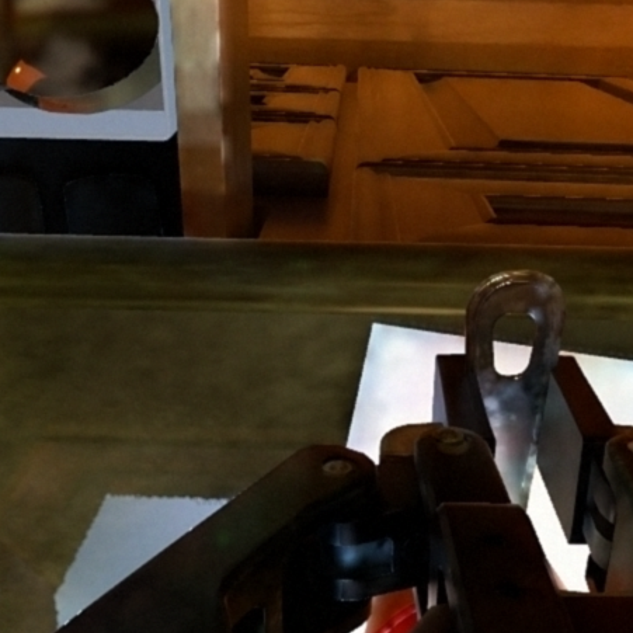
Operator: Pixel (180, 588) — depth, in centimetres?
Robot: Somewhere near 9.4 centimetres.
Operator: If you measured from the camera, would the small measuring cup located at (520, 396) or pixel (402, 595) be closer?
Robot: The small measuring cup located at (520, 396) sits closer.
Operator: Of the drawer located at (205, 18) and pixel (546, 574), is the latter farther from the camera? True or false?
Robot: false
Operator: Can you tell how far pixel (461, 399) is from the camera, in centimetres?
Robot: 14.5 centimetres from the camera.
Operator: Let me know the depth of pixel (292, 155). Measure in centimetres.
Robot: Roughly 46.1 centimetres from the viewpoint.
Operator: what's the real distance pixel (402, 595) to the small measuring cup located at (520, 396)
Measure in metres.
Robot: ~0.060 metres
